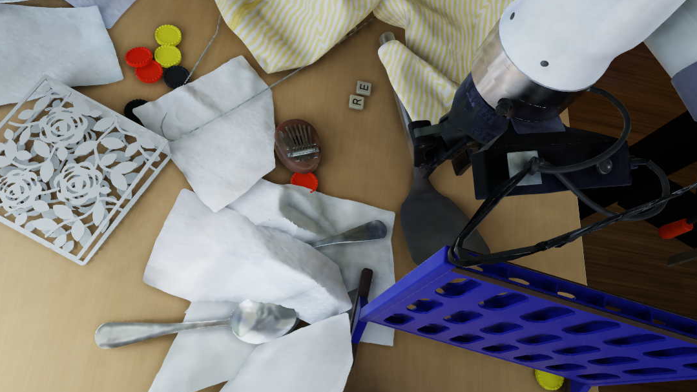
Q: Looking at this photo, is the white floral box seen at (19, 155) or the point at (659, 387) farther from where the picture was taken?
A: point at (659, 387)
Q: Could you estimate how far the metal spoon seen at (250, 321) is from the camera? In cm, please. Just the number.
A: 49.6
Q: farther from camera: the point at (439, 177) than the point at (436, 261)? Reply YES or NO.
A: YES.
